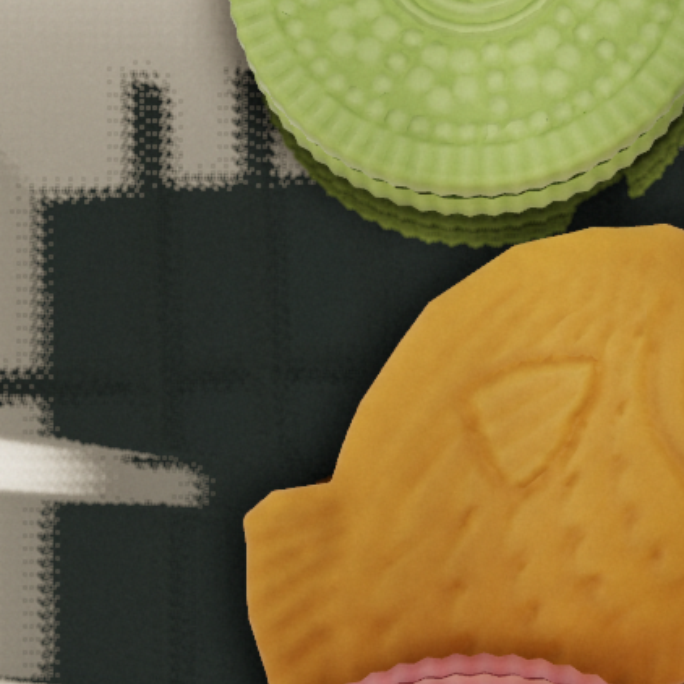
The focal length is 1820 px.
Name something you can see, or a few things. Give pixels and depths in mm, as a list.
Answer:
- fish-shaped cookie (615, 446): 137 mm

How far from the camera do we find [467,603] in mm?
136

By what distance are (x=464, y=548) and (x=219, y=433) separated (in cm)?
3.3

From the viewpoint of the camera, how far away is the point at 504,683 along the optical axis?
129mm

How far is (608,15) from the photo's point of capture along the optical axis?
15.9 centimetres

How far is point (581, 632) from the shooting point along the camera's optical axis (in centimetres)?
13.7

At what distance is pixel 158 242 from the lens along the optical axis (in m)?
0.167

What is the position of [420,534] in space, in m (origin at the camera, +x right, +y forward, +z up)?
(0.006, 0.138, -0.015)

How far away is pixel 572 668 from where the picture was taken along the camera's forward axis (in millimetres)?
134

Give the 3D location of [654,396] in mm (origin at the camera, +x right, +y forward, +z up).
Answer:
(24, 138, -4)

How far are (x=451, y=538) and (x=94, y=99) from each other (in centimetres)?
5.9

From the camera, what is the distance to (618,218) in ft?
0.537

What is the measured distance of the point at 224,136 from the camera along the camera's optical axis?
16.9cm
